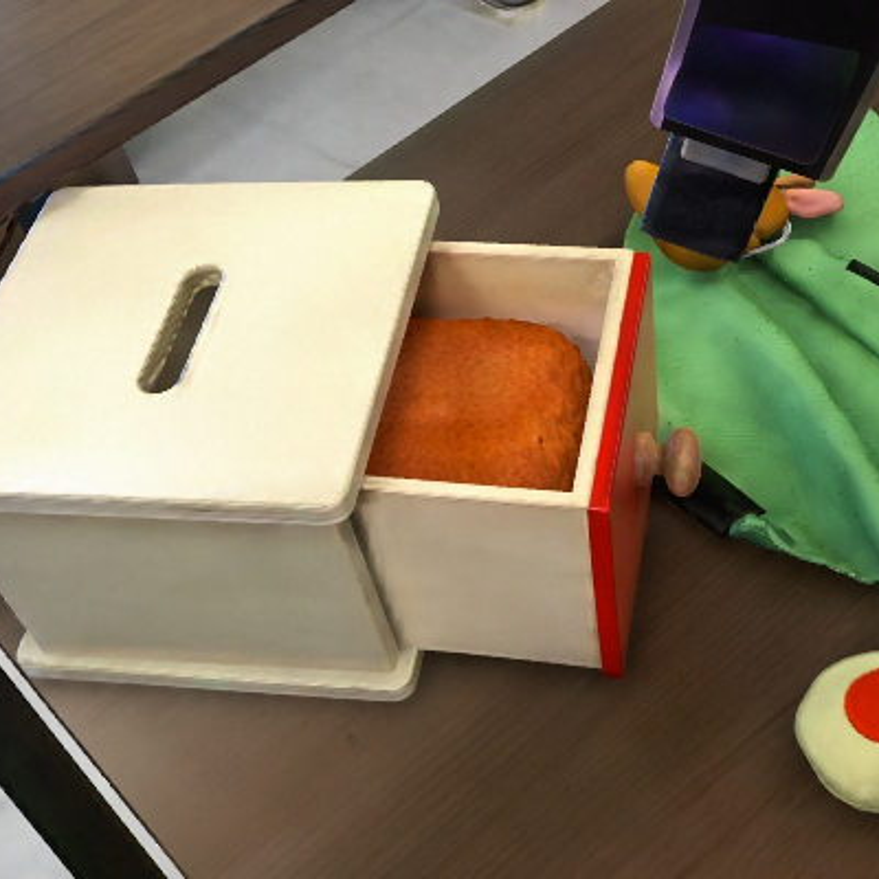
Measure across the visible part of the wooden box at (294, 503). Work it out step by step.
Physical size ≈ 18.0 cm
Opposite edges: (294, 182), (294, 693)
Size in pixels = 693 − 182 = 511 px
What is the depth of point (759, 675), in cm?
46.0
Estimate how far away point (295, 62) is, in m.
2.112
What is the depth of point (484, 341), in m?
0.485
